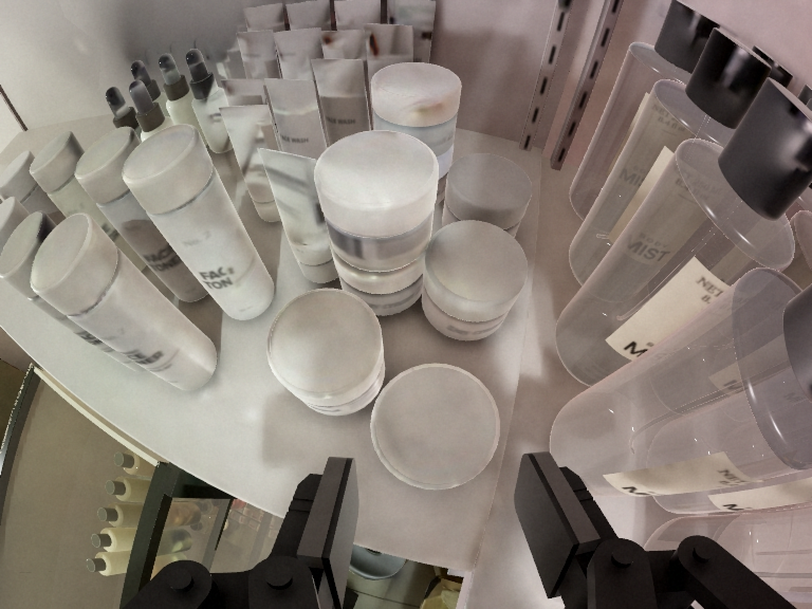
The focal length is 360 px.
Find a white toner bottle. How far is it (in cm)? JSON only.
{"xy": [245, 289], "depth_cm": 16.1}
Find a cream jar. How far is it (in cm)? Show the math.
Location: (429, 435)
Endpoints: (370, 426), (500, 426)
Span in pixels = 500 - 370 = 130 px
Actual span ~ 4.6 cm
Distance = focal length * actual span / span in pixels = 360 * 4.6 / 130 = 12.7 cm
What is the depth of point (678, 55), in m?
0.11
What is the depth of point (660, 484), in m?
0.08
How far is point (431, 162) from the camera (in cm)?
12.6
